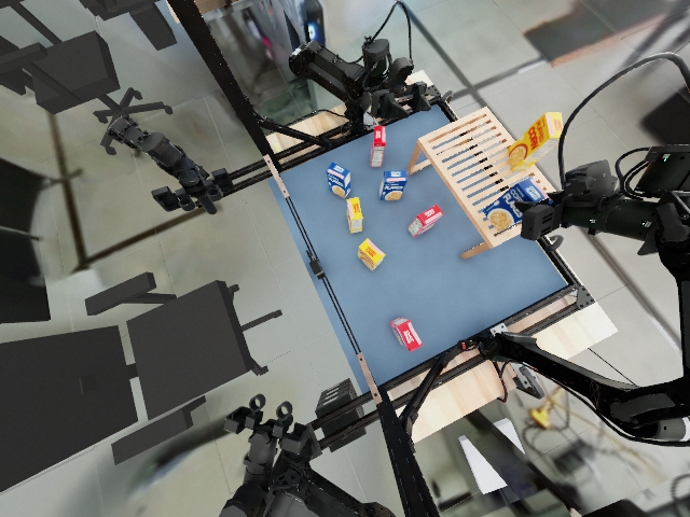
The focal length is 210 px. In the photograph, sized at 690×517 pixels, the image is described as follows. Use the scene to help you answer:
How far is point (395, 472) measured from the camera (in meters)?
0.331

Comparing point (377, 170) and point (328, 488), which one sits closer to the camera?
point (328, 488)

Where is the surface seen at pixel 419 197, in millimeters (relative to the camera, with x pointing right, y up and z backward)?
(284, 231, -801)

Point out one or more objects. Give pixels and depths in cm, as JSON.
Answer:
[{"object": "red cereal box", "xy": [403, 333], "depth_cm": 58.0}, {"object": "blue cereal box", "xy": [512, 215], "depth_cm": 50.2}, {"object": "wooden slatted shelf", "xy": [425, 143], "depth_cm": 65.7}, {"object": "yellow cereal box", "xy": [519, 156], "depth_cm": 59.5}]

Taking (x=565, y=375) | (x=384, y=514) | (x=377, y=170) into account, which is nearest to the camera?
(x=565, y=375)

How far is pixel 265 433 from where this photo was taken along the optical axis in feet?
1.492

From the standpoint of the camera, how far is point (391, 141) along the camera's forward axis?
85.8 cm

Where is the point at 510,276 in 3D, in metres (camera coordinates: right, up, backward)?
(0.570, -0.061, -0.726)

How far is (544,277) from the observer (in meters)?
0.722

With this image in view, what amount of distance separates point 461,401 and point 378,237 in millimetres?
582

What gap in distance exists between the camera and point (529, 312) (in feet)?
2.230

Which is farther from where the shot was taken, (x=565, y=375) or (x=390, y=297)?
(x=390, y=297)

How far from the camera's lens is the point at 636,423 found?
283 mm

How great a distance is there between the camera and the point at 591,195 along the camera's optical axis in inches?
13.80

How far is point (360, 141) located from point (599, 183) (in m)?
0.720

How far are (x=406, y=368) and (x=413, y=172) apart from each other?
70.5 centimetres

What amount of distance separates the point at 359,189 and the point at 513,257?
23.74 inches

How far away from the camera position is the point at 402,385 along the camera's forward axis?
2.186ft
